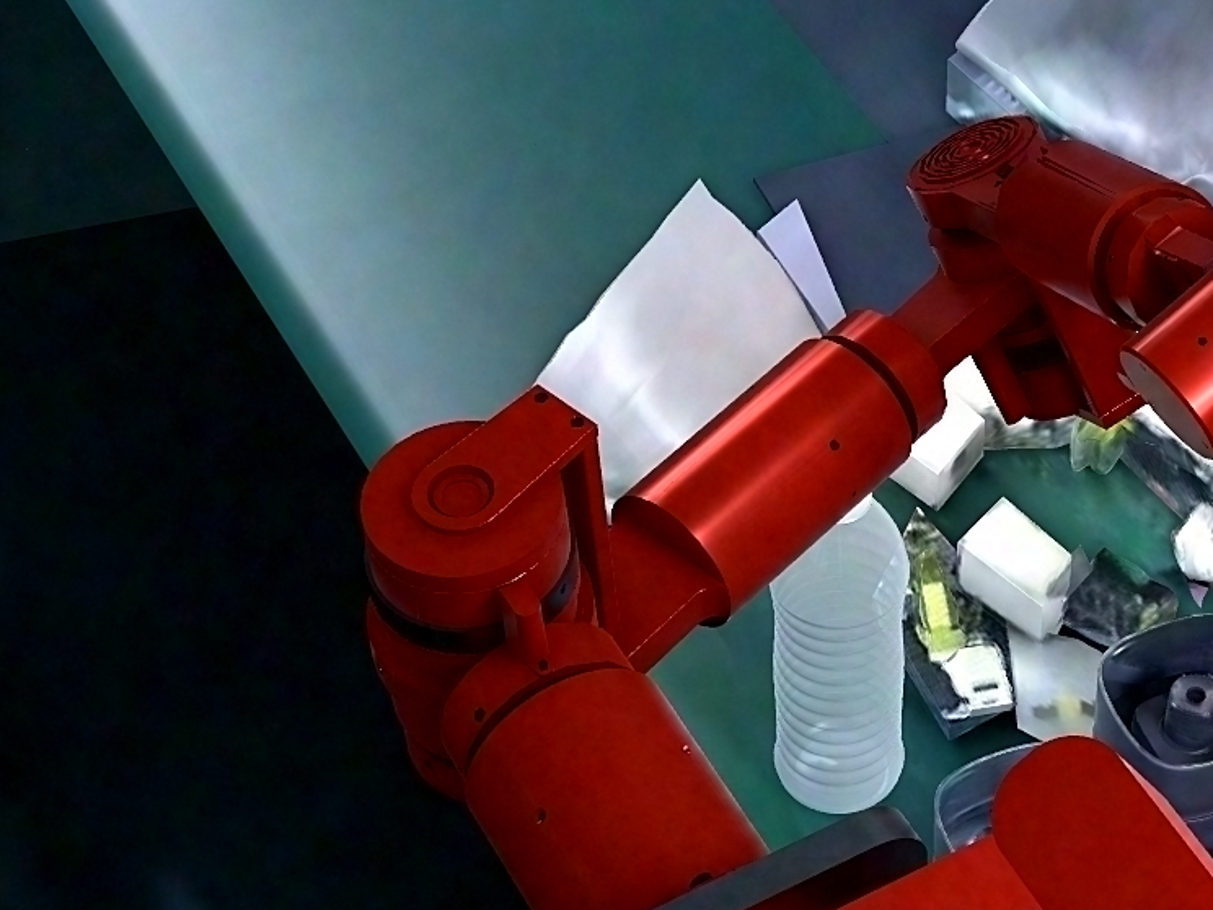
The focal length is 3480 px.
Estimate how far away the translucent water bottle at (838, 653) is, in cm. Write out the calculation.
Actual span ≈ 6.3 cm
Opposite edges: (772, 653), (902, 653)
Span in pixels = 902 - 772 = 130 px
Distance from the camera = focal length · actual span / span in pixels = 3480 · 6.3 / 130 = 168.6 cm
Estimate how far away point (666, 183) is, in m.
2.061
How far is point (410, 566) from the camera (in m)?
1.238
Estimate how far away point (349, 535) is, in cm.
284.0
